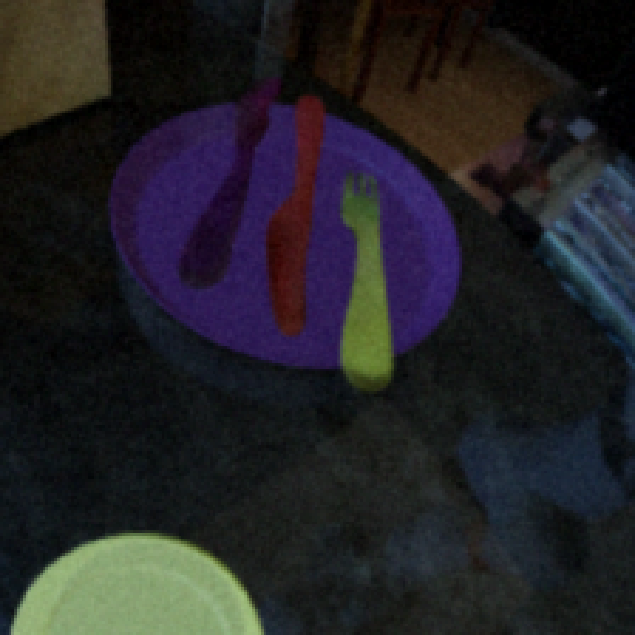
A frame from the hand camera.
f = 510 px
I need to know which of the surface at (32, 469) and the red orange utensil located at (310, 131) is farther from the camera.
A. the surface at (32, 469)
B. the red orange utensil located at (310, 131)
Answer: B. the red orange utensil located at (310, 131)
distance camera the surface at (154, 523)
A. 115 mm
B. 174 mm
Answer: B. 174 mm
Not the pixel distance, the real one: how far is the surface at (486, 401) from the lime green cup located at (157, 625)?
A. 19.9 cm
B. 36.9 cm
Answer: A. 19.9 cm
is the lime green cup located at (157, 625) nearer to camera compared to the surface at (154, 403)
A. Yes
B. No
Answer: A. Yes
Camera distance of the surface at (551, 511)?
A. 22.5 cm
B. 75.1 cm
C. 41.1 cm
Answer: A. 22.5 cm
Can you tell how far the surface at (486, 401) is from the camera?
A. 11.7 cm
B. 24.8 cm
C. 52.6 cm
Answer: B. 24.8 cm
